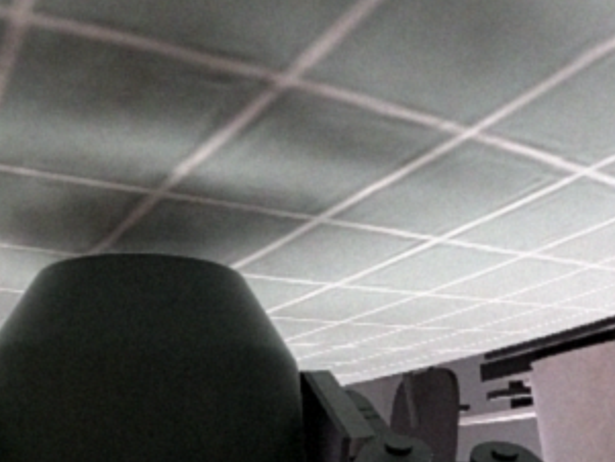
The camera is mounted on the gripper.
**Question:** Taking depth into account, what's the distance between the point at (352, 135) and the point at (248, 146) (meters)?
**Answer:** The distance is about 0.018 m.

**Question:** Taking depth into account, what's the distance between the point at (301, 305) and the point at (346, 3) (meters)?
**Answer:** The distance is about 0.165 m.

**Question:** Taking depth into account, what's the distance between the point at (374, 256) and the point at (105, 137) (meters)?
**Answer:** The distance is about 0.096 m.

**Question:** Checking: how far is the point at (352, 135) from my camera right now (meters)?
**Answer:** The point at (352, 135) sits about 0.116 m away.

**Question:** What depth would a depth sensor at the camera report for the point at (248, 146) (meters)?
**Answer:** It's roughly 0.116 m from the lens.

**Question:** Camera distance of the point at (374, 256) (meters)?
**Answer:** Looks like 0.186 m.

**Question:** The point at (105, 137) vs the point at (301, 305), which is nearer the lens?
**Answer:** The point at (105, 137), I think.

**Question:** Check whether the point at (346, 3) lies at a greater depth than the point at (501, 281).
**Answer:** no

